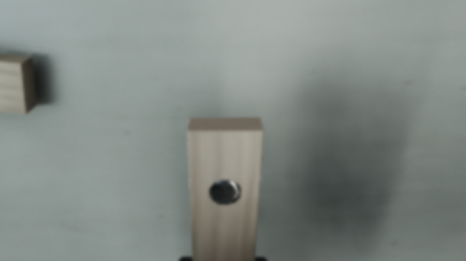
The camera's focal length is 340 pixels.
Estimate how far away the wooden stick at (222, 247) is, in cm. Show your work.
Real span ≈ 1.7 cm
Endpoints: (191, 247), (255, 247)
Span in the image = 255 - 191 = 64 px
Distance = focal length * real span / span in the image = 340 * 1.7 / 64 = 9.0 cm
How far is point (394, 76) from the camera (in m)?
0.118
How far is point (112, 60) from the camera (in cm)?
11.4
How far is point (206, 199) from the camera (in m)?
0.085
